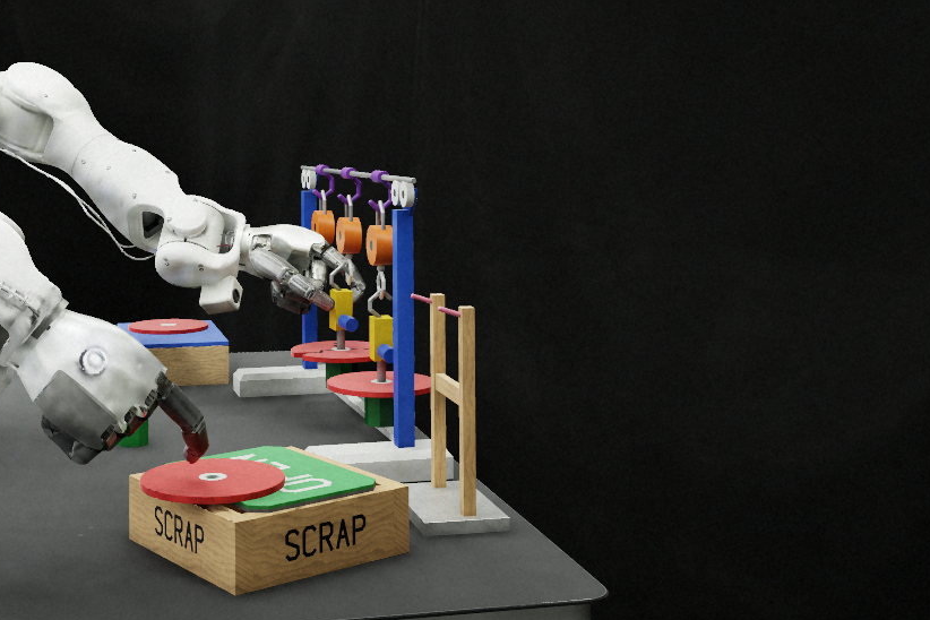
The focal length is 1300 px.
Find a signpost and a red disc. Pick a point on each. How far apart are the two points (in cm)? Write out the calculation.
Signpost: at (464, 502), depth ≈ 118.2 cm
Red disc: at (208, 479), depth ≈ 110.2 cm
Difference across the image ≈ 23.1 cm
Depth difference = 118.2 - 110.2 = 8.0 cm
Distance = √(difference across the image² + depth difference²) = √(23.1² + 8.0²) = 24.4 cm
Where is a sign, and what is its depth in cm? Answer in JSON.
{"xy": [317, 487], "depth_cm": 109.7}
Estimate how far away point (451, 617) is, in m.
1.00
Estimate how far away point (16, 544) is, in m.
1.15
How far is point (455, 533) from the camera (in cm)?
116.9
